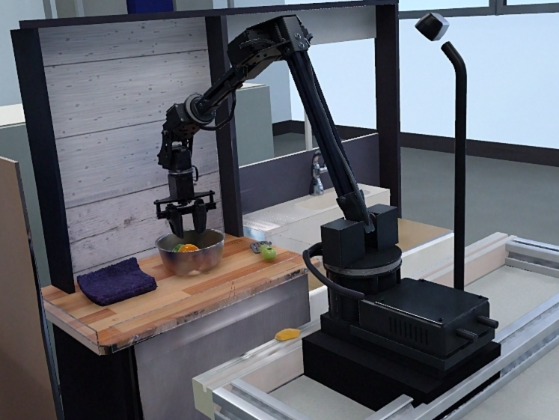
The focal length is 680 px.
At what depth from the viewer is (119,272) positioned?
1.059 meters

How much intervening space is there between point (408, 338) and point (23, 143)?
1.132m

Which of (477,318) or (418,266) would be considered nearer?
(477,318)

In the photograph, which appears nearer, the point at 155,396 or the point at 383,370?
the point at 383,370

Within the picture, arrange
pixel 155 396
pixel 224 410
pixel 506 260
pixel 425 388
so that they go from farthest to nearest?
1. pixel 506 260
2. pixel 155 396
3. pixel 224 410
4. pixel 425 388

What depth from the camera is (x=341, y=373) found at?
0.795 m

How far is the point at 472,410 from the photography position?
29.70 inches

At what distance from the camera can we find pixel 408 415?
0.686m

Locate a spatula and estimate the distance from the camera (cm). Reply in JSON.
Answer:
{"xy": [272, 252], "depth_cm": 110.7}

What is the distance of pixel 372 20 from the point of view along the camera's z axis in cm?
146.1

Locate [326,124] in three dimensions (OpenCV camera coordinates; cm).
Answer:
(5.6, -10.2, 80.6)

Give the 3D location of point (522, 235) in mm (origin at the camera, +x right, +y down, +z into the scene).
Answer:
(967, 101, 2683)

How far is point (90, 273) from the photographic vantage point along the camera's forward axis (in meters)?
1.042

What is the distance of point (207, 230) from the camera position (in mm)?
1149

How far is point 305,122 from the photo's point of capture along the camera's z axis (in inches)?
54.57

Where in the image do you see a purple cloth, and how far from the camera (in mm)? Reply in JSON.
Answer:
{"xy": [116, 287], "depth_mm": 1002}

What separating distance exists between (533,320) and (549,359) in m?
0.056

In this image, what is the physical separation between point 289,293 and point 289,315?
39 mm

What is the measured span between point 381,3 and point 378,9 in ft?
0.221
